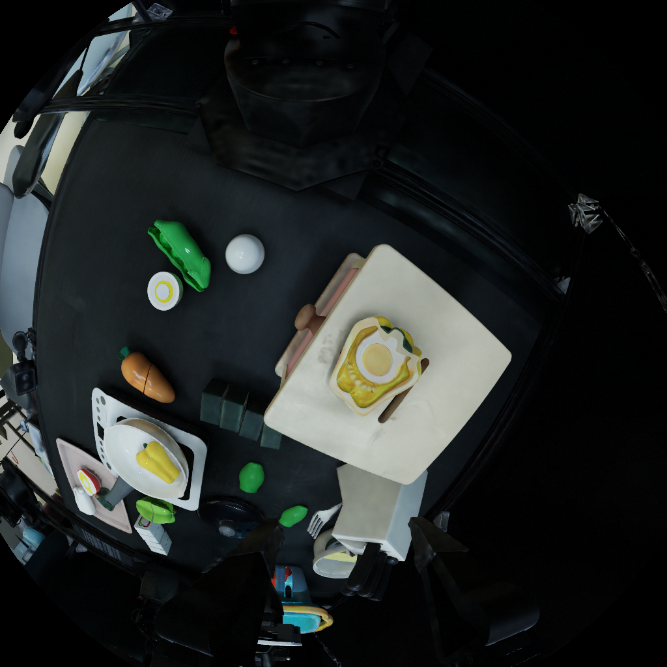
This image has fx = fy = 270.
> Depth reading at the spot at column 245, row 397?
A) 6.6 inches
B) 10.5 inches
B
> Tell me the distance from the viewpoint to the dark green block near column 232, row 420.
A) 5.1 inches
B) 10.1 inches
B
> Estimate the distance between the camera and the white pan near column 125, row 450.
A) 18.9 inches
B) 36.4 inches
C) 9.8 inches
C
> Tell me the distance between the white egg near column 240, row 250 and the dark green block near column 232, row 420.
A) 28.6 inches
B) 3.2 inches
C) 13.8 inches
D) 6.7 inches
D
